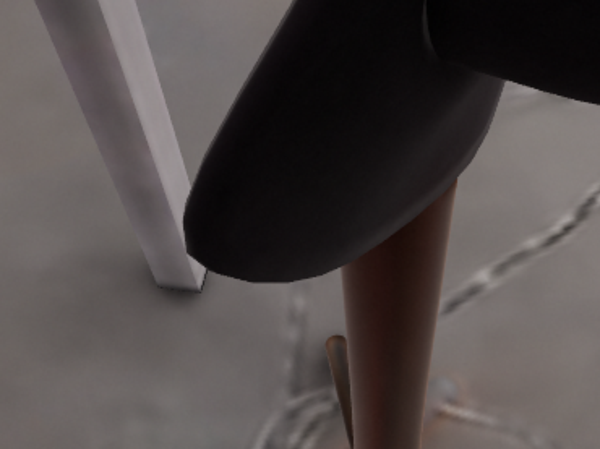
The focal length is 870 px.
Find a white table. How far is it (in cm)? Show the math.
Pixel: (107, 85)
Opposite edges: (84, 114), (159, 82)
Apparent size = sqrt((159 - 84)**2 + (114 - 82)**2) = 82 px
Real size ~ 6.3 cm
Distance from the camera = focal length * real size / apparent size = 870 * 6.3 / 82 = 66.8 cm
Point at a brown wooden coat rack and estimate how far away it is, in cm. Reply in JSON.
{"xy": [409, 268], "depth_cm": 23.9}
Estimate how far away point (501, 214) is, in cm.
94.4
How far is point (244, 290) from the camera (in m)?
0.91
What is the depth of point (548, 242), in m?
0.93
